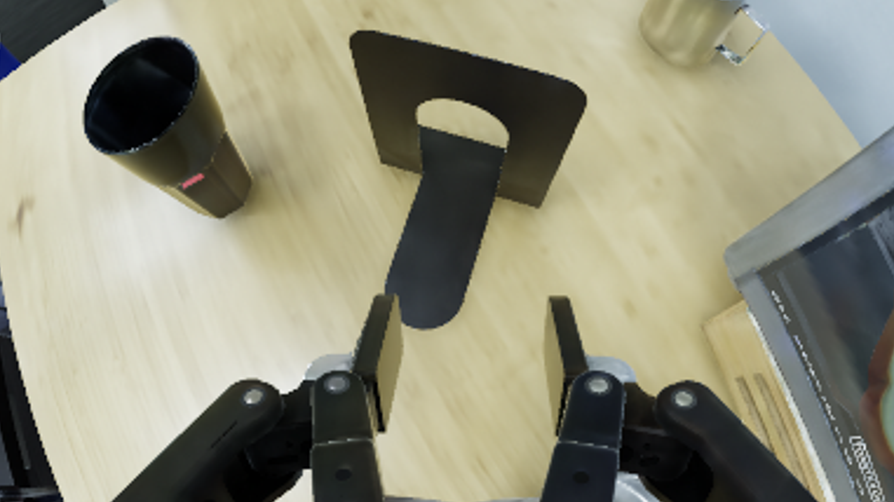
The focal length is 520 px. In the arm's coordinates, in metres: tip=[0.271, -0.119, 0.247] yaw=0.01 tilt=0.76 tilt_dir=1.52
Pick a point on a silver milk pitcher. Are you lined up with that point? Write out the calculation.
Silver milk pitcher: pixel (705, 1)
Going straight down, the gripper lands at: (460, 362)
Gap right in the image ≈ 0.177 m
Gap up in the image ≈ 0.248 m
Image right, in the arm's axes = (cos(yaw), sin(yaw)) = (cos(0.01), sin(0.01)) = (1.000, 0.010)
Image up, in the arm's axes = (-sin(yaw), cos(yaw)) = (-0.010, 1.000)
Move = gap right * image right + gap up * image up = 0.177 * (1.000, 0.010) + 0.248 * (-0.010, 1.000) = (0.175, 0.250) m
Target = tip + move = (0.271, -0.119) + (0.175, 0.250) = (0.446, 0.131) m
Distance to move = sqrt(0.175^2 + 0.250^2) = 0.305 m
Lined up (within 0.02 m)? 0.305 >= 0.02, so no
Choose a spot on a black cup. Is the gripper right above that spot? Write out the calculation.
Black cup: pixel (163, 95)
Going straight down, the gripper lands at: (460, 362)
Gap right in the image ≈ -0.198 m
Gap up in the image ≈ 0.147 m
Image right, in the arm's axes = (cos(yaw), sin(yaw)) = (cos(0.01), sin(0.01)) = (1.000, 0.010)
Image up, in the arm's axes = (-sin(yaw), cos(yaw)) = (-0.010, 1.000)
Move = gap right * image right + gap up * image up = -0.198 * (1.000, 0.010) + 0.147 * (-0.010, 1.000) = (-0.199, 0.145) m
Target = tip + move = (0.271, -0.119) + (-0.199, 0.145) = (0.072, 0.026) m
Distance to move = sqrt((-0.199)^2 + 0.145^2) = 0.246 m
Lined up (within 0.02 m)? 0.246 >= 0.02, so no
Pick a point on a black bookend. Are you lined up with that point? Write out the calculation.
Black bookend: pixel (393, 76)
Going straight down, the gripper lands at: (460, 362)
Gap right in the image ≈ -0.039 m
Gap up in the image ≈ 0.130 m
Image right, in the arm's axes = (cos(yaw), sin(yaw)) = (cos(0.01), sin(0.01)) = (1.000, 0.010)
Image up, in the arm's axes = (-sin(yaw), cos(yaw)) = (-0.010, 1.000)
Move = gap right * image right + gap up * image up = -0.039 * (1.000, 0.010) + 0.130 * (-0.010, 1.000) = (-0.040, 0.130) m
Target = tip + move = (0.271, -0.119) + (-0.040, 0.130) = (0.231, 0.011) m
Distance to move = sqrt((-0.040)^2 + 0.130^2) = 0.136 m
Lined up (within 0.02 m)? 0.136 >= 0.02, so no
